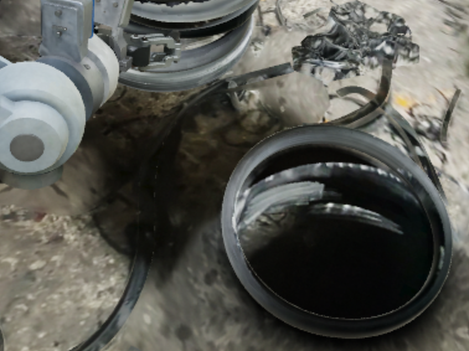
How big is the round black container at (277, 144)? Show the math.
Real size: about 25.7 cm
Edges: (222, 231), (451, 231)
Apparent size = 451 - 222 = 229 px
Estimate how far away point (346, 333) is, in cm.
57.4
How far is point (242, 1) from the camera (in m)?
0.689
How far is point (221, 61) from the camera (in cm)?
78.1
